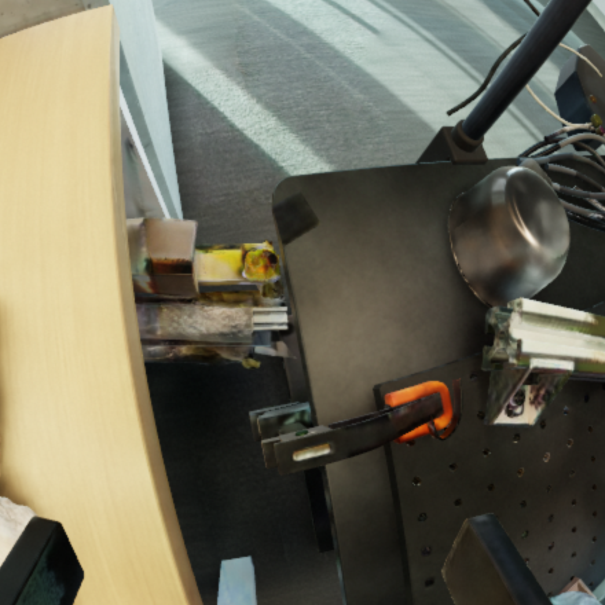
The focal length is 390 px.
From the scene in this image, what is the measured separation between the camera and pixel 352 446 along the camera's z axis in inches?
6.91

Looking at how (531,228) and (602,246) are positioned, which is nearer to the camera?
(531,228)

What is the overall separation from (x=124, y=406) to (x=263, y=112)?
1093mm

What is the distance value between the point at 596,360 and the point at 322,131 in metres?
1.068

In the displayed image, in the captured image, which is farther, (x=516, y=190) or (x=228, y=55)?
(x=228, y=55)

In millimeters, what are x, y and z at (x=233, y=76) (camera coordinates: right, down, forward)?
(-215, -735, 1099)

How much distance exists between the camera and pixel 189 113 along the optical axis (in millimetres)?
1048

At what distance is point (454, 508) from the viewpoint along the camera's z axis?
8.22 inches

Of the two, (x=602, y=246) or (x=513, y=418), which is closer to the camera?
(x=513, y=418)

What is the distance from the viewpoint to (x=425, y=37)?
4.211 ft

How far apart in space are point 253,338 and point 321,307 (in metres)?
0.470

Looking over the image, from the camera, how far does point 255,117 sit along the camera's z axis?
107.7cm

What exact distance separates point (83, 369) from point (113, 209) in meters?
0.104

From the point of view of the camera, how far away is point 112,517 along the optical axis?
0.614ft

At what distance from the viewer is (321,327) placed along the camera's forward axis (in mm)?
231

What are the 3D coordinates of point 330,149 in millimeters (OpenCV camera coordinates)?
(91, -453, 1092)

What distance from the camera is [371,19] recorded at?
4.133 ft
